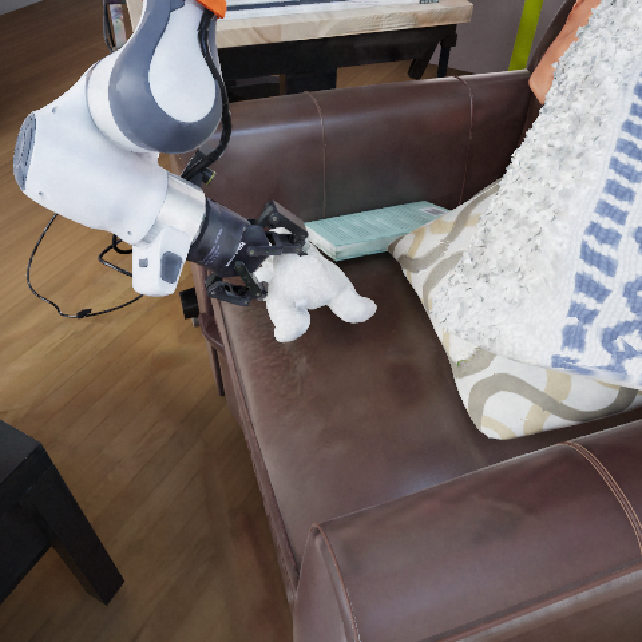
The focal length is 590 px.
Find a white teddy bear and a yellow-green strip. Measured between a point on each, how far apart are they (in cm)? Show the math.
White teddy bear: pixel (296, 276), depth ≈ 71.6 cm
Yellow-green strip: pixel (519, 56), depth ≈ 224.6 cm
Difference in the image plane ≈ 126.6 cm
Depth difference = 224.6 - 71.6 = 153.0 cm
Total distance = √(difference in the image plane² + depth difference²) = √(126.6² + 153.0²) = 198.6 cm
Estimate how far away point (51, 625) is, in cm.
101.0
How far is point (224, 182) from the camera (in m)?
0.94
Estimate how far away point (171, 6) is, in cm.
49.2
